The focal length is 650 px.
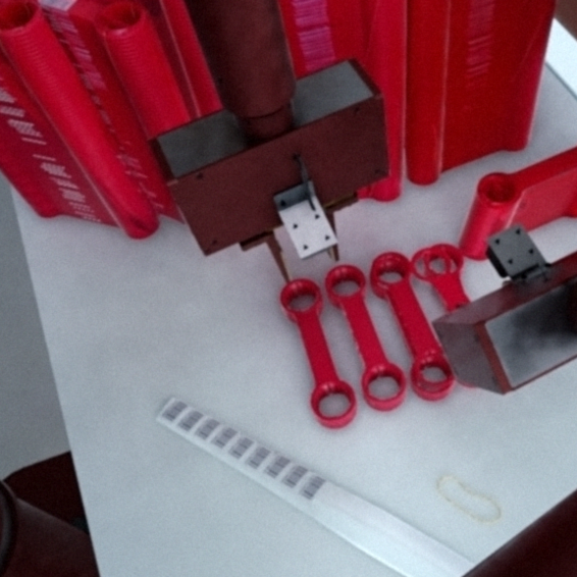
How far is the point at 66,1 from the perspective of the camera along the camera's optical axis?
0.517 meters

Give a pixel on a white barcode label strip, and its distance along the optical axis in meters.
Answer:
(179, 417), 0.595 meters

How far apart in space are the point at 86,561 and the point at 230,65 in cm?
60.5

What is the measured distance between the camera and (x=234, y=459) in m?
0.564

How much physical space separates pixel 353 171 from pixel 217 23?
0.145 metres

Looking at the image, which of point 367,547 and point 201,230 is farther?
point 367,547

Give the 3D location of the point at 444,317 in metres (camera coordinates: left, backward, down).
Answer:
(-0.099, -0.402, 0.018)

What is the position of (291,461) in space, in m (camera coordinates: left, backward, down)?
(-0.003, -0.557, 0.148)

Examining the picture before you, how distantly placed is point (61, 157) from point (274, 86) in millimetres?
342

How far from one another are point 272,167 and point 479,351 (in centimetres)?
17.0

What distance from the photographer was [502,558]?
22.6cm

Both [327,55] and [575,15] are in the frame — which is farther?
[575,15]

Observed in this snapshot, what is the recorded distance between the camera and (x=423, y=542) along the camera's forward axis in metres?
0.502

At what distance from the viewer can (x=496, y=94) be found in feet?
2.121

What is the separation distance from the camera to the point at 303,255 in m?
0.437

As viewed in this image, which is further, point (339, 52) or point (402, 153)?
point (402, 153)

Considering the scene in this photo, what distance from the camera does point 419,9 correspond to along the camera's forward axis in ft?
1.763

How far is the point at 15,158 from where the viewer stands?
2.209ft
